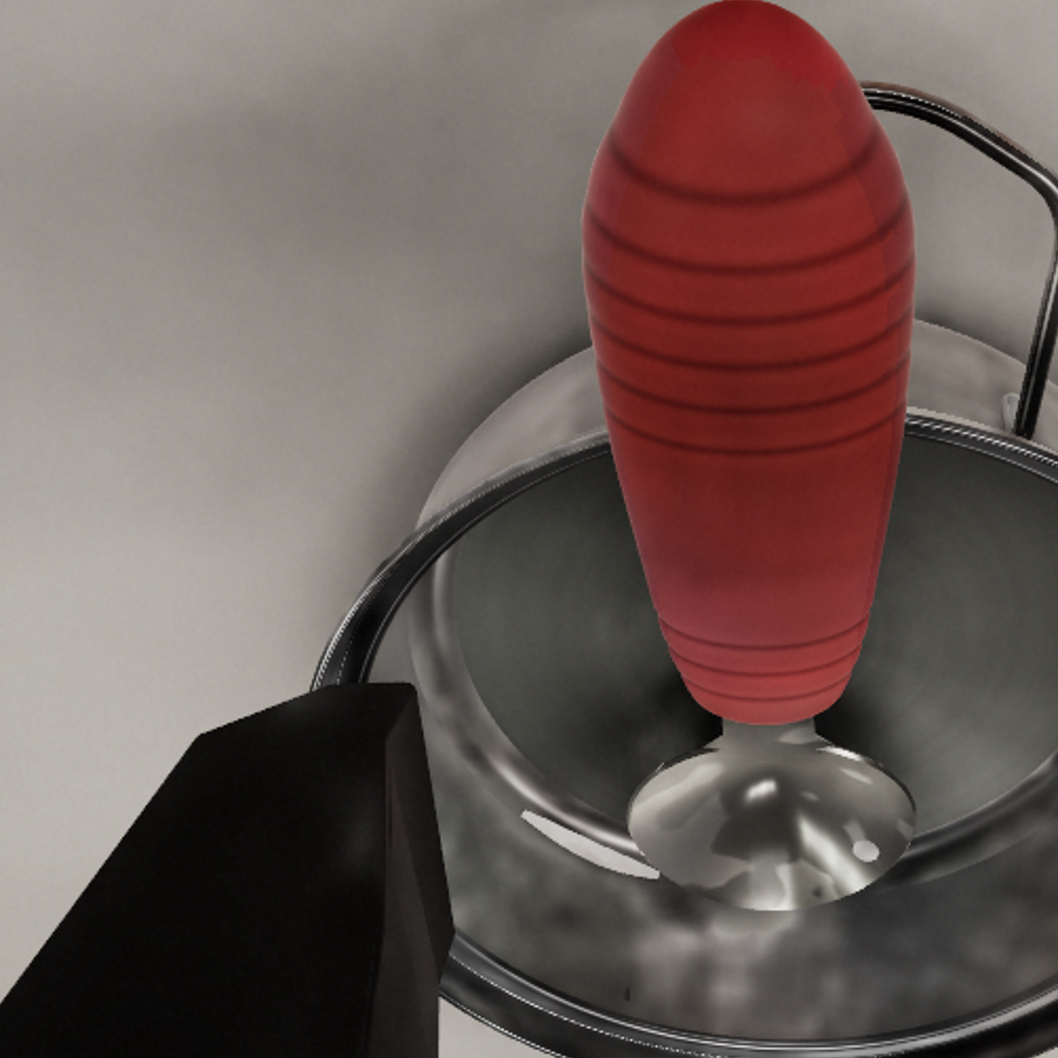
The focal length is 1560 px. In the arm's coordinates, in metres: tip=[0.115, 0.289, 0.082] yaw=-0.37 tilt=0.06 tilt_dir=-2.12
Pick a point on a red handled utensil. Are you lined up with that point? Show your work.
Red handled utensil: pixel (747, 119)
Spot straight below the gripper: (762, 483)
Error right in the picture ≈ -0.002 m
Error up in the picture ≈ 0.032 m
Picture right, in the arm's axes = (cos(yaw), sin(yaw)) = (cos(-0.37), sin(-0.37)) = (0.932, -0.362)
Picture up, in the arm's axes = (-sin(yaw), cos(yaw)) = (0.362, 0.932)
Move = error right × picture right + error up × picture up = -0.002 × (0.932, -0.362) + 0.032 × (0.362, 0.932) = (0.010, 0.031) m
Goal = tip + move = (0.115, 0.289) + (0.010, 0.031) = (0.125, 0.320) m
Distance to move = √(0.010² + 0.031²) = 0.033 m
Lined up (within 0.02 m)? 0.033 ≥ 0.02, so no
